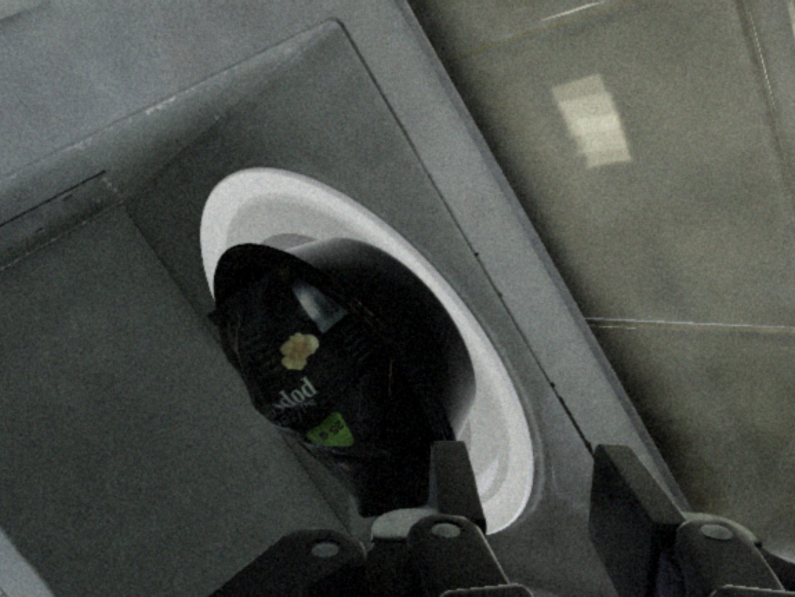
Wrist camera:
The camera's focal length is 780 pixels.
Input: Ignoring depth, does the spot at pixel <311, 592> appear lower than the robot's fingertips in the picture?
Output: Yes
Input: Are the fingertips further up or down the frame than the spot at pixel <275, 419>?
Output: Down
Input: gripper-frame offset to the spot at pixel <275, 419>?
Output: 0.087 metres left, 0.062 metres down and 0.216 metres forward
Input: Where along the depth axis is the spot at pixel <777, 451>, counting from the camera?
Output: Approximately 0.380 metres
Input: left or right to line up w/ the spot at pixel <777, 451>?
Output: Right
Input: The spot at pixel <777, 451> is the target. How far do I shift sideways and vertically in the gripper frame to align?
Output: 0.158 metres right and 0.074 metres down
